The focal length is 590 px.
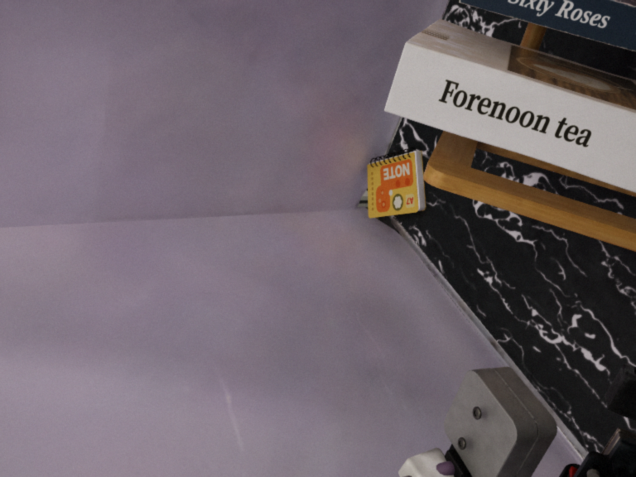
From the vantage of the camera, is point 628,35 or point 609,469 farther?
point 628,35

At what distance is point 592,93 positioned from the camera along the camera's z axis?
34.8cm

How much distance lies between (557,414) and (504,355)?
0.301 feet

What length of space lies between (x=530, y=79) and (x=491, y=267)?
1.238 ft

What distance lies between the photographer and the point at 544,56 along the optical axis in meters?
0.443

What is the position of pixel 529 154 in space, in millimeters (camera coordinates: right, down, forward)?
(125, -50, 350)

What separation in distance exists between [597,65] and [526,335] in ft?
0.937

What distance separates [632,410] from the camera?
25.9cm

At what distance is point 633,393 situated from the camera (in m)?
0.255

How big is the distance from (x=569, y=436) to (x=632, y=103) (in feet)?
1.310

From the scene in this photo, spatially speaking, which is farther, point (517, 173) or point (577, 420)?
point (517, 173)

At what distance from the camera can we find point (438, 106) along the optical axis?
1.162 ft

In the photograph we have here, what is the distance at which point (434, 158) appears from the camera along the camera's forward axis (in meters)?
0.416

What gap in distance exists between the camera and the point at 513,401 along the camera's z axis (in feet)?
0.861

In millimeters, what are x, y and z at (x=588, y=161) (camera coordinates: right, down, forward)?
(156, -45, 342)

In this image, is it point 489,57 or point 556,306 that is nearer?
point 489,57

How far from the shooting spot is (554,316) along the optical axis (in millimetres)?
613
